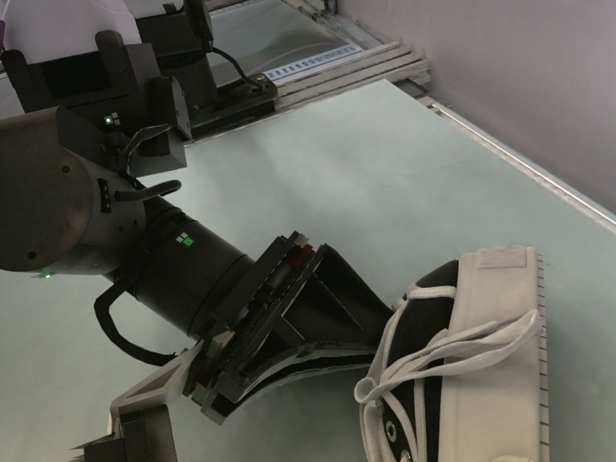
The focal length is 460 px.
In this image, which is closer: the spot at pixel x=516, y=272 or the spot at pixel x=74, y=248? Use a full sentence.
For the spot at pixel x=516, y=272 versus the spot at pixel x=74, y=248, closer to the camera is the spot at pixel x=74, y=248.
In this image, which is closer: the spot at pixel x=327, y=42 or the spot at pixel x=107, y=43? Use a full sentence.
For the spot at pixel x=327, y=42 versus the spot at pixel x=107, y=43, closer to the camera is the spot at pixel x=107, y=43.
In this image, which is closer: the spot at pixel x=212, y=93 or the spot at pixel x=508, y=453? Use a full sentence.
For the spot at pixel x=212, y=93 versus the spot at pixel x=508, y=453, closer to the camera is the spot at pixel x=508, y=453.
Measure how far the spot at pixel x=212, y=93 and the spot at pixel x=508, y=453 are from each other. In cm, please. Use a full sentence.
A string stretched from the spot at pixel x=212, y=93 to the spot at pixel x=508, y=453 would measure 49.4 centimeters.
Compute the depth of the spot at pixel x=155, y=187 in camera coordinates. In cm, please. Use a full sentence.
The spot at pixel x=155, y=187 lies at roughly 22.5 centimeters from the camera.
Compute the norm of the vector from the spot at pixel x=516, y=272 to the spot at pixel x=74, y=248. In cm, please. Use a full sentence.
A straight line from the spot at pixel x=516, y=272 to the spot at pixel x=74, y=248 would be 21.0 centimeters long.
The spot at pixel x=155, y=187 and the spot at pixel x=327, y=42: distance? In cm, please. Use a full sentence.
A straight line from the spot at pixel x=155, y=187 to the spot at pixel x=327, y=42 would be 58.1 centimeters long.
